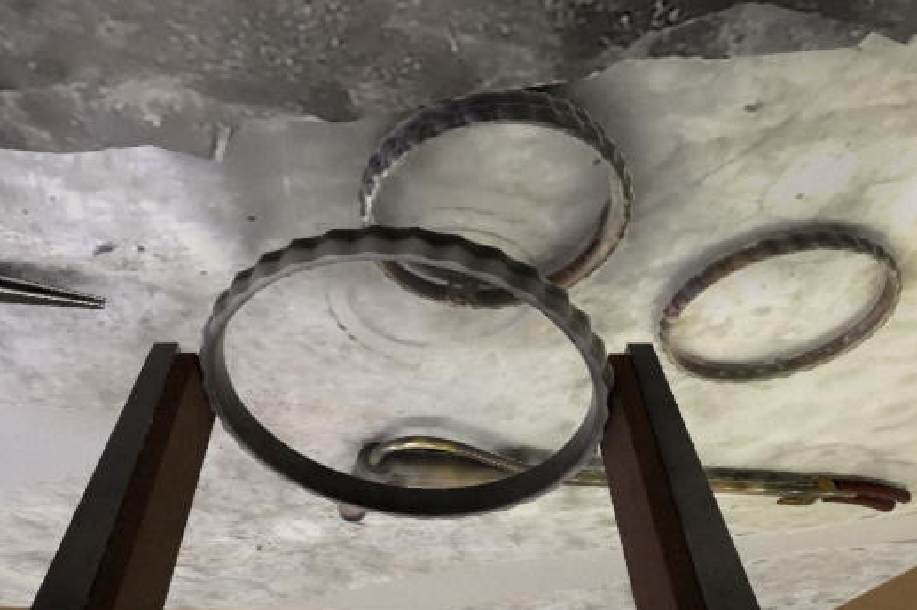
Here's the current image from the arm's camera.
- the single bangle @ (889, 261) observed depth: 18.2 centimetres.
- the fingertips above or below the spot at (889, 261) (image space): Below.
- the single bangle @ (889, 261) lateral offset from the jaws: Right: 12.5 centimetres.
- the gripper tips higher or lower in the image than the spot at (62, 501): Higher.
